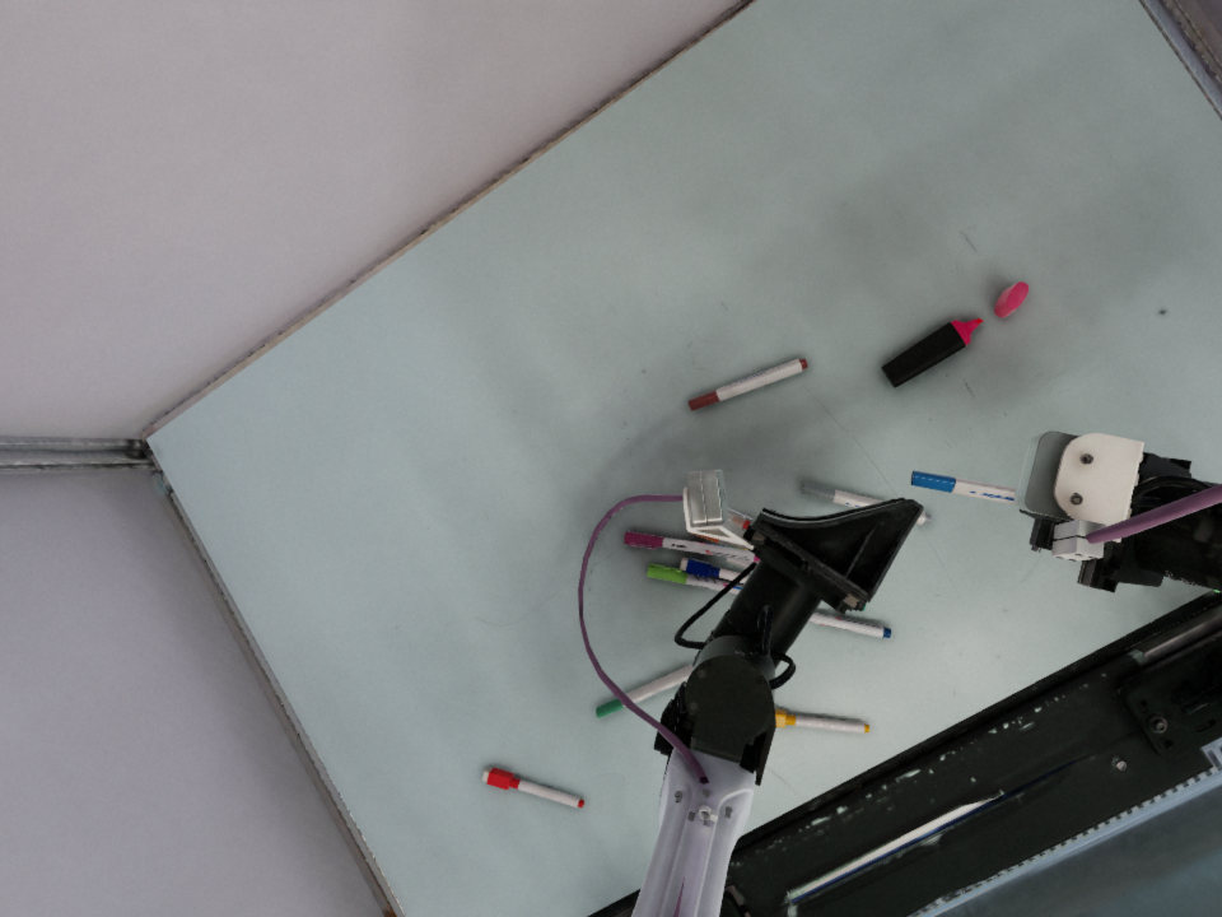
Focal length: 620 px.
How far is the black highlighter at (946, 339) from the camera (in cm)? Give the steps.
Real span: about 10.1 cm
Opposite edges: (887, 378), (980, 319)
Apparent span = sqrt((980 - 887)^2 + (378 - 319)^2) = 110 px
Depth = focal length * real span / apparent span = 620 * 10.1 / 110 = 56.9 cm
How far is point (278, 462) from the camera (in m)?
0.692
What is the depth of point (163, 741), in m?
0.627
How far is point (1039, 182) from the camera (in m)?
0.579
